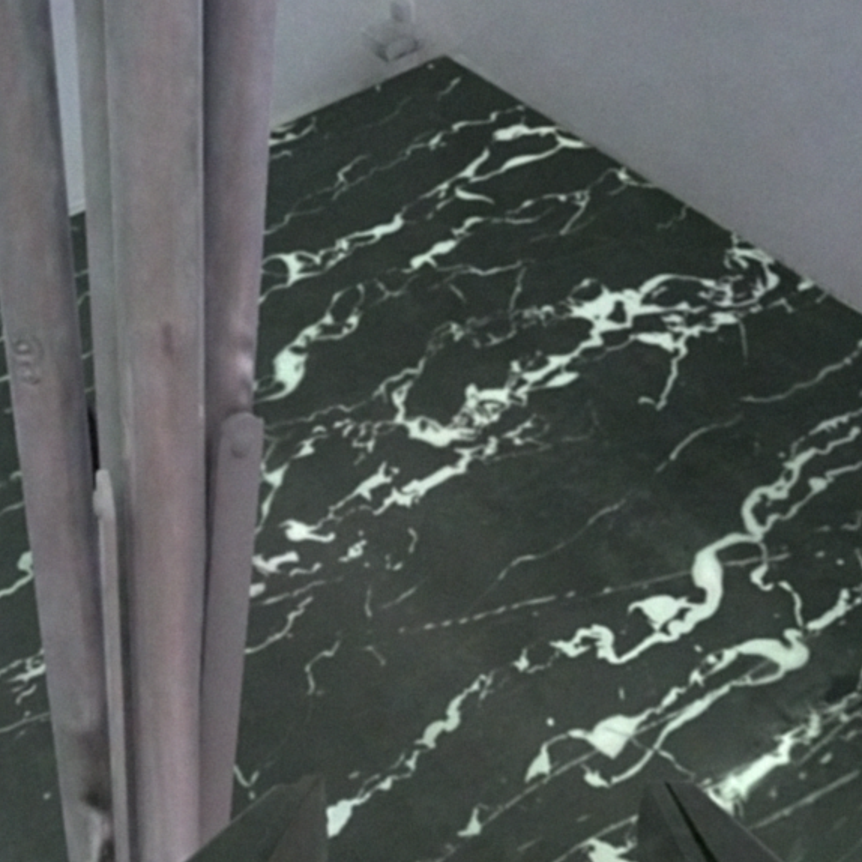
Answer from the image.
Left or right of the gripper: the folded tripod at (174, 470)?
left
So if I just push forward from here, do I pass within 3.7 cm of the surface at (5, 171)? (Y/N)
N
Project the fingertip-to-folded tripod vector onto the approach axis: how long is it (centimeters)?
8.1
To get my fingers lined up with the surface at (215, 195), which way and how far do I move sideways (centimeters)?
left by 4.7
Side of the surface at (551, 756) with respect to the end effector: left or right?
right
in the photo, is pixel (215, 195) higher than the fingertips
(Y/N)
Y
